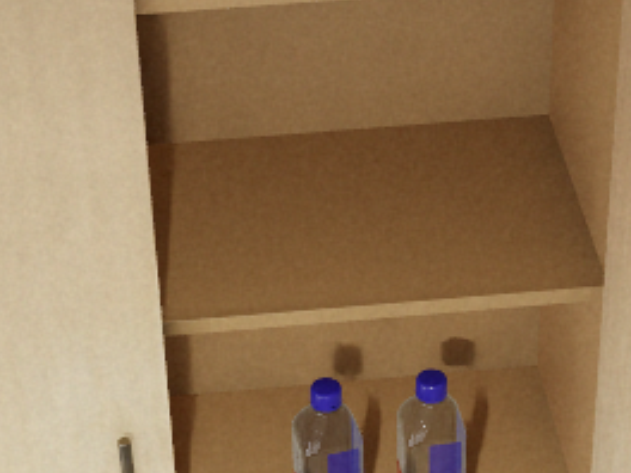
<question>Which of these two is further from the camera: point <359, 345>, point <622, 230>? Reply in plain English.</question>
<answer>Depth comparison of point <359, 345> and point <622, 230>: the farther is point <359, 345>.</answer>
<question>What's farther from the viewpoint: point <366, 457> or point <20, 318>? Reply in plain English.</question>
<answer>In terms of distance to the camera, between point <366, 457> and point <20, 318> the larger belongs to point <366, 457>.</answer>
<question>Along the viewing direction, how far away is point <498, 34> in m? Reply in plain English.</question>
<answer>Point <498, 34> has a depth from the camera of 2.14 m.</answer>
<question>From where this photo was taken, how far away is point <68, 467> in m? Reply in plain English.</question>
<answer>Seen from the camera, point <68, 467> lies at a depth of 1.99 m.</answer>
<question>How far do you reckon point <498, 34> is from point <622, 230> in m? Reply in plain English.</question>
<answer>Measured point to point, point <498, 34> and point <622, 230> are 0.36 m apart.</answer>
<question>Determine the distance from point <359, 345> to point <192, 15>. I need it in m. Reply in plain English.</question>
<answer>In the real scene, point <359, 345> and point <192, 15> are separated by 0.45 m, point to point.</answer>
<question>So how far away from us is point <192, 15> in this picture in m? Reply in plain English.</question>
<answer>From the look of it, point <192, 15> is 2.09 m from the camera.</answer>
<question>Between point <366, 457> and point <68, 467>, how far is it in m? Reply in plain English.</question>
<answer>A string stretched from point <68, 467> to point <366, 457> would measure 0.40 m.</answer>
